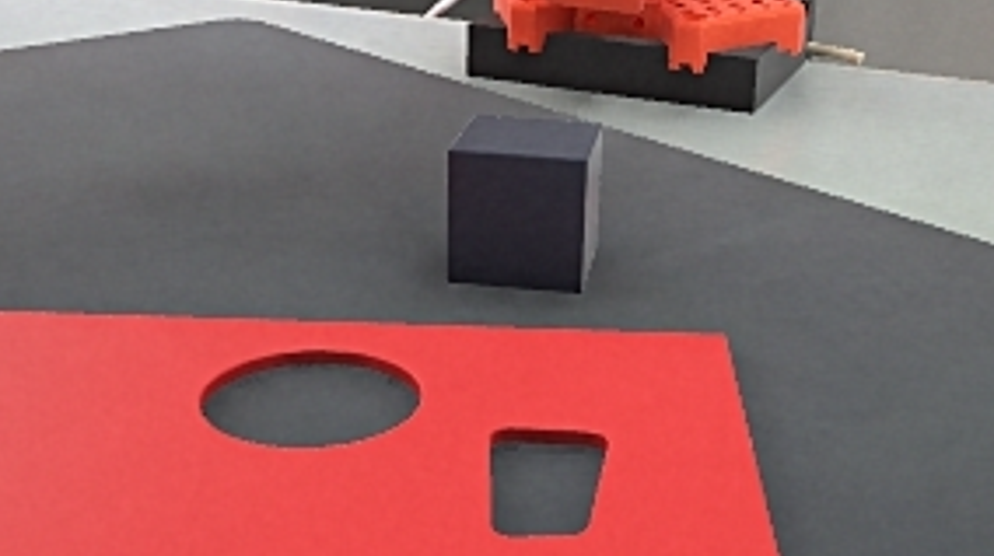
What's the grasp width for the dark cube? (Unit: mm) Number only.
32
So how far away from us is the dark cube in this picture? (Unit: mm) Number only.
313
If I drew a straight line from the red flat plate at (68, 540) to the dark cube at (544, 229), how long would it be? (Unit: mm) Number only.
127
